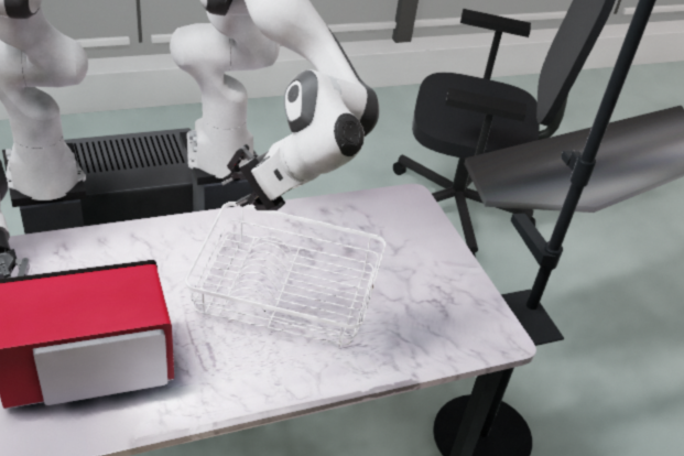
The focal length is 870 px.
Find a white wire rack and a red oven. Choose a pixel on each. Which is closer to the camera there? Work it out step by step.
White wire rack: pixel (372, 236), depth ≈ 204.7 cm
Red oven: pixel (95, 335), depth ≈ 160.9 cm
Comparison: 160.9 < 204.7
Closer: red oven
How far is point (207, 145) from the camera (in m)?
2.205
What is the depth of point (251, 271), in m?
2.054
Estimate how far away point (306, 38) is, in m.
1.614
